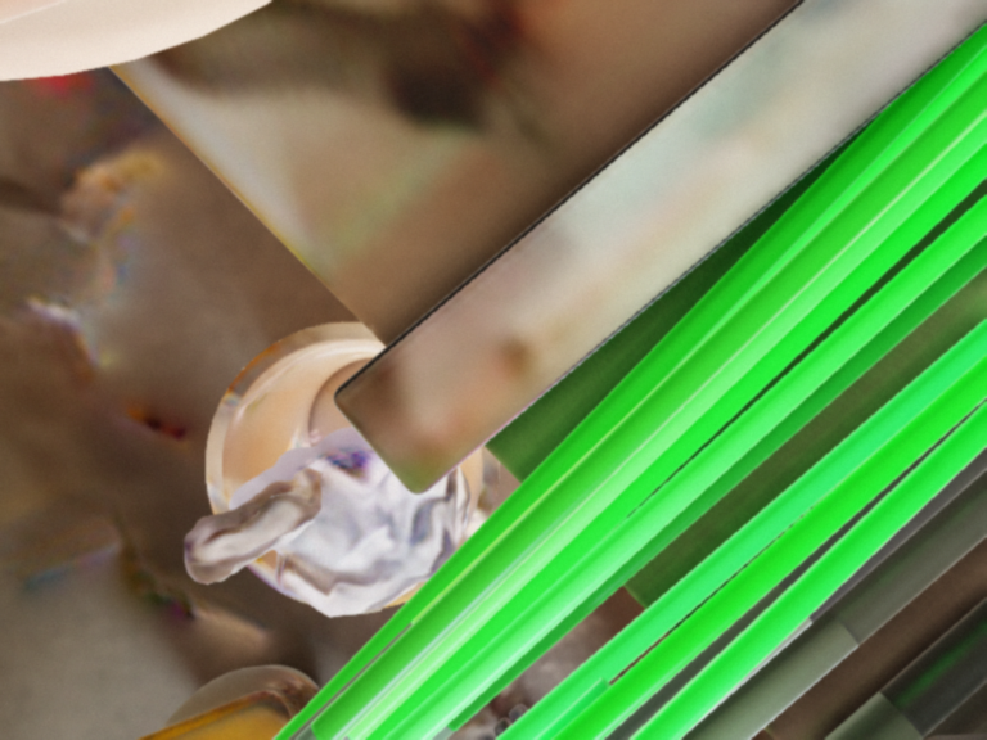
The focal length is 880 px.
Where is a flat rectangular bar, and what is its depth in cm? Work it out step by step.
Pixel: (663, 190)
Endpoints: (618, 152), (706, 257)
Size in pixels = sqrt((706 - 618)^2 + (257 - 152)^2) = 137 px
Physical size: about 2.7 cm
Distance from the camera = focal length * physical size / size in pixels = 880 * 2.7 / 137 = 17.3 cm
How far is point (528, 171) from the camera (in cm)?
18.9
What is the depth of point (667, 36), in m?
0.188
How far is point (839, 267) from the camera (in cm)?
17.7
